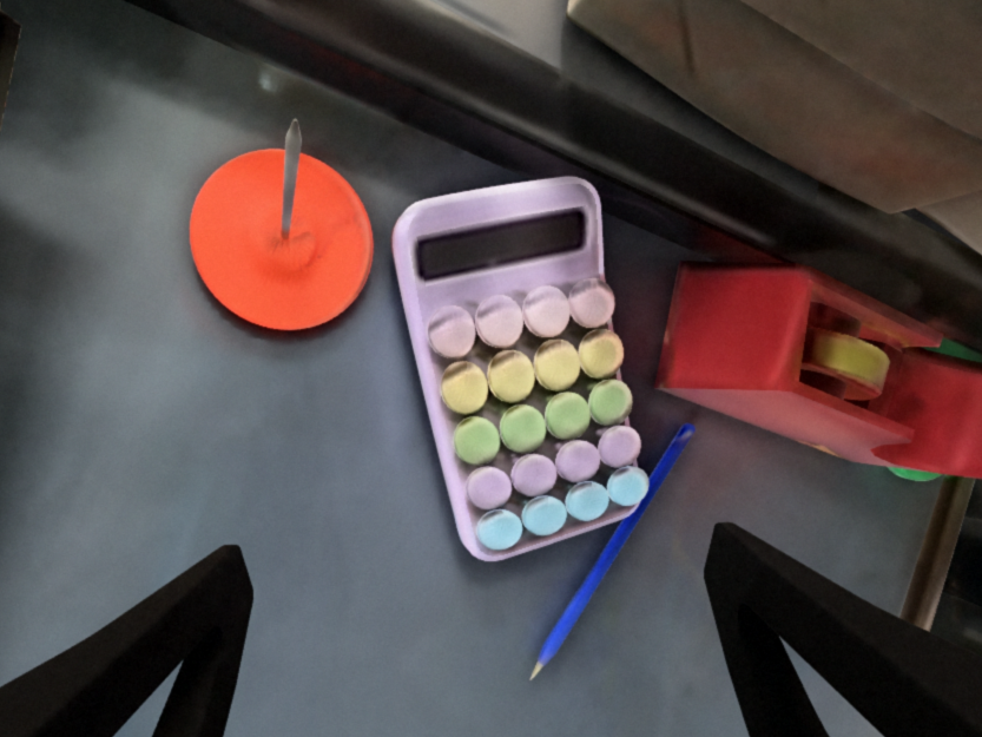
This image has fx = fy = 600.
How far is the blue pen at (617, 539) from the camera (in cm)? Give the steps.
Physical size ≈ 14.1 cm
Edge pixels: (530, 678), (691, 424)
Apparent size = √((691 - 530)² + (678 - 424)²) = 301 px
Depth = focal length × physical size / apparent size = 600 × 14.1 / 301 = 28.1 cm
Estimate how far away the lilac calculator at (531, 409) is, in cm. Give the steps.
Physical size ≈ 14.4 cm
Edge pixels: (488, 187), (558, 541)
Apparent size = √((558 - 488)² + (541 - 187)²) = 361 px
Depth = focal length × physical size / apparent size = 600 × 14.4 / 361 = 23.9 cm
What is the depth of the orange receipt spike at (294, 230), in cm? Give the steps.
Physical size ≈ 6.5 cm
Edge pixels: (208, 288), (354, 191)
Apparent size = √((354 - 208)² + (288 - 191)²) = 175 px
Depth = focal length × physical size / apparent size = 600 × 6.5 / 175 = 22.3 cm
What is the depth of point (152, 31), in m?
0.21
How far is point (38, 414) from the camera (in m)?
0.21
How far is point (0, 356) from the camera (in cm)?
21.0
